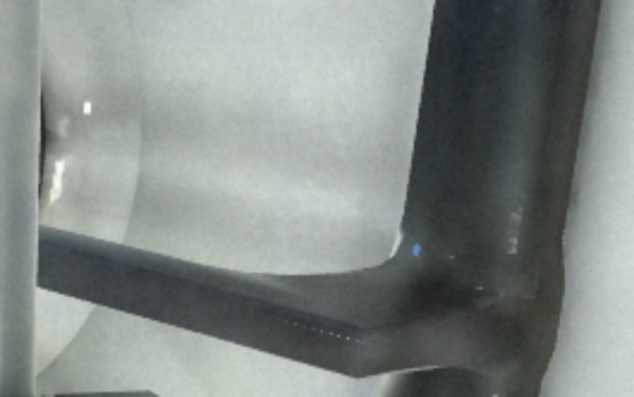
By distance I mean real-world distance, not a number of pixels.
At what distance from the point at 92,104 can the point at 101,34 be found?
11 mm

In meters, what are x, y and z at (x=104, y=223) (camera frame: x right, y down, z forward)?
(-0.035, 0.004, 0.295)

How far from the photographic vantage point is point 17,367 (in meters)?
0.092

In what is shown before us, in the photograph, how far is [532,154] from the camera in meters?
0.232

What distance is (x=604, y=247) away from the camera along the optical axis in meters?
0.238

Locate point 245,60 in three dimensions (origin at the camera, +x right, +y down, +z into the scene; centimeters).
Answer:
(-1.1, -2.1, 28.3)

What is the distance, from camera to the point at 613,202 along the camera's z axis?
0.778ft

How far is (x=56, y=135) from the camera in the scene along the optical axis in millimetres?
290

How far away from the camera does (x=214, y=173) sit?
0.288 meters

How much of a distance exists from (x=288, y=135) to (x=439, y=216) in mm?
49

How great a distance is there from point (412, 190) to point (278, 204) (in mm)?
44

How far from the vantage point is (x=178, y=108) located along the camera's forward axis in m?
0.289

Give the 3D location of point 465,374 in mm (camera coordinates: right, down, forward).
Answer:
(19, 23, 238)

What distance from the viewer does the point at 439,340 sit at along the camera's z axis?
9.02 inches

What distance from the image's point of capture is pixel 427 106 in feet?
0.792

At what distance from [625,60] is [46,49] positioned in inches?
3.89
